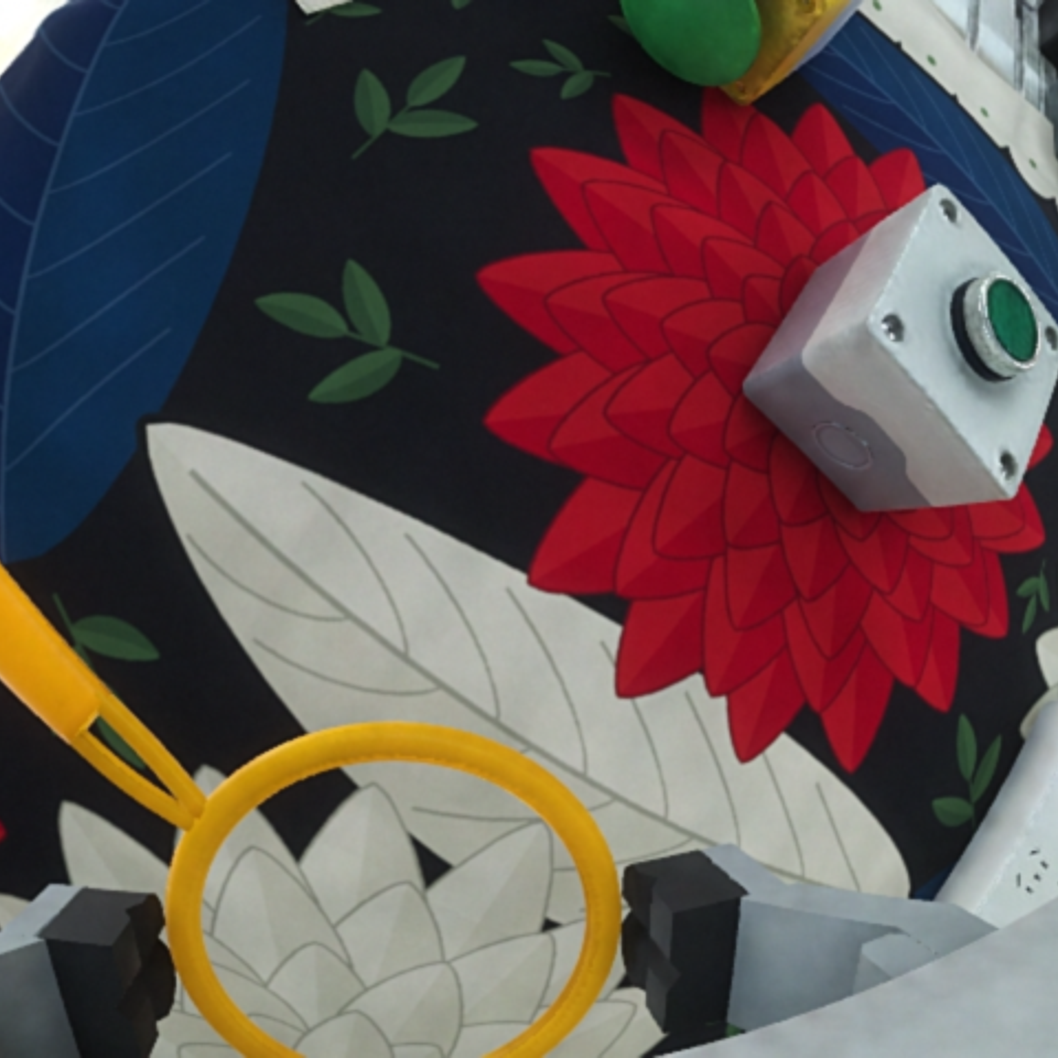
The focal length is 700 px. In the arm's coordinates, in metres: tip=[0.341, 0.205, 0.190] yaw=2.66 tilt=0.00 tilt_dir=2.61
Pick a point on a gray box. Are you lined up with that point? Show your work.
Gray box: at (955, 353)
Where the gripper would land: (387, 719)
Gap right in the picture ~ 0.156 m
Gap up in the picture ~ 0.092 m
Picture right, in the arm's axes = (cos(yaw), sin(yaw)) = (cos(2.66), sin(2.66)) = (-0.886, 0.463)
Picture up, in the arm's axes = (-sin(yaw), cos(yaw)) = (-0.463, -0.886)
Move = gap right * picture right + gap up * picture up = 0.156 * (-0.886, 0.463) + 0.092 * (-0.463, -0.886) = (-0.181, -0.009) m
Target = tip + move = (0.341, 0.205) + (-0.181, -0.009) = (0.160, 0.196) m
Length of the move = sqrt((-0.181)**2 + (-0.009)**2) = 0.181 m
Lined up (within 0.02 m)? 0.181 >= 0.02, so no
